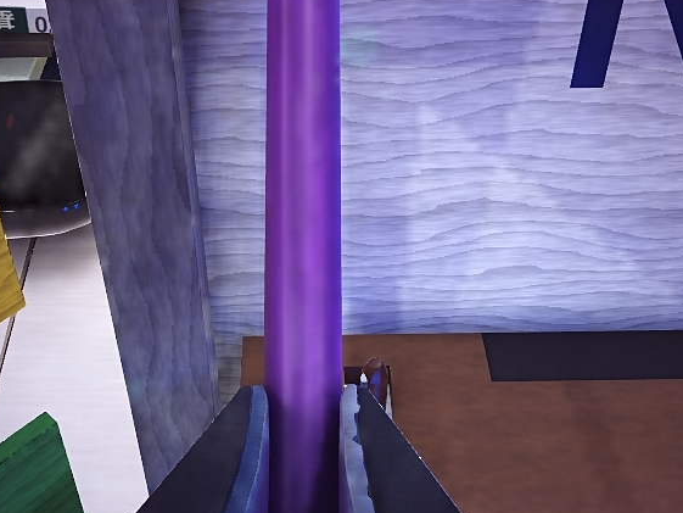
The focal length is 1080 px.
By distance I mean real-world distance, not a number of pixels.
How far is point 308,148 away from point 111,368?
335 mm

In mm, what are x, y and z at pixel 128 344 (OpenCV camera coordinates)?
(-50, 21, 253)

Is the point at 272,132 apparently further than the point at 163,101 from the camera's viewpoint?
No

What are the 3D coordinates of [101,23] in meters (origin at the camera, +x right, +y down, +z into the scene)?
(-0.042, -0.041, 0.189)

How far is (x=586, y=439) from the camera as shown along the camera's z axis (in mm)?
241

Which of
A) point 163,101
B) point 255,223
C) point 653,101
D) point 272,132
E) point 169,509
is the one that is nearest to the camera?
point 169,509

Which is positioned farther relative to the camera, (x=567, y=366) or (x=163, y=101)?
(x=567, y=366)

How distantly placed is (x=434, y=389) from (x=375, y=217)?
0.043 meters

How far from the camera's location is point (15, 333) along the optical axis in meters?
0.443

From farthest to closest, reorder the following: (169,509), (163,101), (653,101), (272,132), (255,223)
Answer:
(255,223) > (653,101) > (163,101) > (272,132) > (169,509)

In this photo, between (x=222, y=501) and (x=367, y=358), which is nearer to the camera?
(x=222, y=501)

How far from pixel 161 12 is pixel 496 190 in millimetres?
88

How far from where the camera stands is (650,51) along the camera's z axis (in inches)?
8.43

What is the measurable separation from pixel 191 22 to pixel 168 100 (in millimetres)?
16

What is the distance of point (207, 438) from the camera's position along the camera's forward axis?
0.097m

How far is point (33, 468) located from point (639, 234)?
0.494 ft

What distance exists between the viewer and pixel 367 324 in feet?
0.892

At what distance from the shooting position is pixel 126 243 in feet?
0.751

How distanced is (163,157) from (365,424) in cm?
12.3

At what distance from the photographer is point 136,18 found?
189mm

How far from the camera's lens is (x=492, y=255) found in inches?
10.03

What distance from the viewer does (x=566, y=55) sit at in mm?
214

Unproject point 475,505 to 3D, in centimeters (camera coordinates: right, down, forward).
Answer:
(2.8, 5.1, 22.5)
